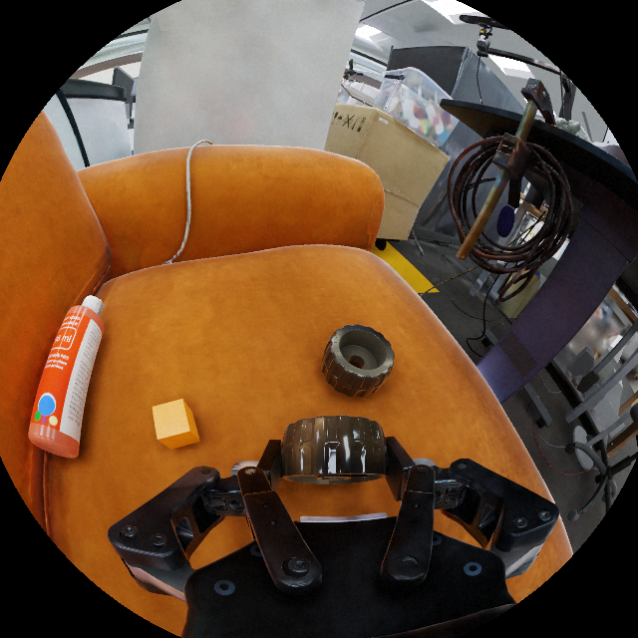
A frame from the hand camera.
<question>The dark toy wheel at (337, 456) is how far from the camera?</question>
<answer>Roughly 9.7 cm.</answer>
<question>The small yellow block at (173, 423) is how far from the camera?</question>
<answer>Roughly 12.8 cm.</answer>
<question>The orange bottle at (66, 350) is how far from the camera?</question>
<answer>Roughly 11.9 cm.</answer>
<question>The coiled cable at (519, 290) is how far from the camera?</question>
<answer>Roughly 23.0 cm.</answer>
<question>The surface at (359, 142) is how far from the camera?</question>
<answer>Roughly 85.9 cm.</answer>
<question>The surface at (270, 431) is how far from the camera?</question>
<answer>Roughly 16.4 cm.</answer>
